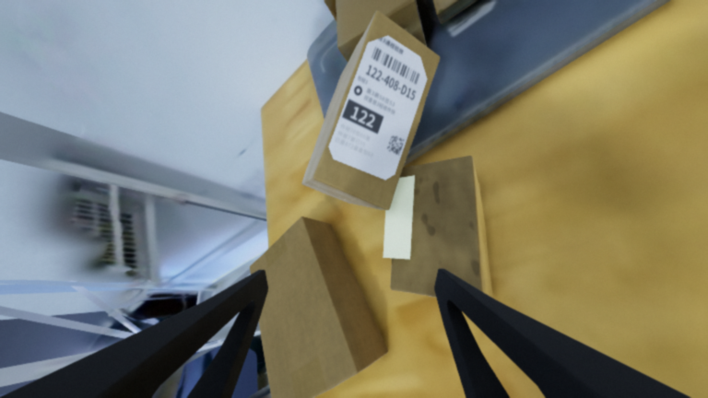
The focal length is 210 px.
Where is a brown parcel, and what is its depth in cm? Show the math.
Location: (388, 76)
Edges: (343, 200), (404, 30)
Size in the image = sqrt((404 - 343)**2 + (200 - 30)**2) = 181 px
Real size ~ 17.1 cm
Depth = focal length * real size / size in the image = 210 * 17.1 / 181 = 19.8 cm
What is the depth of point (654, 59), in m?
0.184
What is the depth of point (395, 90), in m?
0.195
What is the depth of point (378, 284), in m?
0.270
